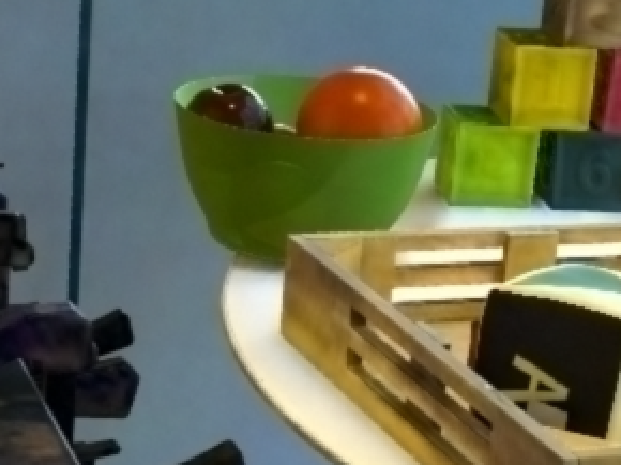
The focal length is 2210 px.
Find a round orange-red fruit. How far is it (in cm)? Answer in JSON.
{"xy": [395, 114], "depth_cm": 122.2}
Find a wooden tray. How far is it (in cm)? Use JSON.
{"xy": [362, 341], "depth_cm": 105.1}
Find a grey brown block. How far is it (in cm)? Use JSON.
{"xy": [607, 3], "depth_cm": 138.8}
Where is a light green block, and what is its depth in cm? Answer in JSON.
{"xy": [463, 176], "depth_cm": 141.1}
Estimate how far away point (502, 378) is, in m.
0.99
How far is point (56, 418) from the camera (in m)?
1.13
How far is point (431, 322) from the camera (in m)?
1.18
